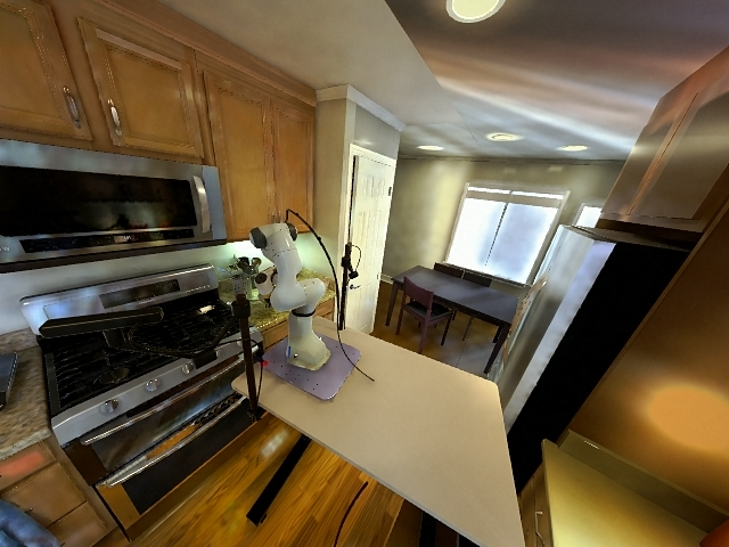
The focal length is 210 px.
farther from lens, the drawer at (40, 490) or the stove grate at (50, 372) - the stove grate
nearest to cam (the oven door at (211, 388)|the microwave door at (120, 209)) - the microwave door
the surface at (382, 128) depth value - 182.7 cm
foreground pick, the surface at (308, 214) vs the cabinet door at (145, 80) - the cabinet door at (145, 80)
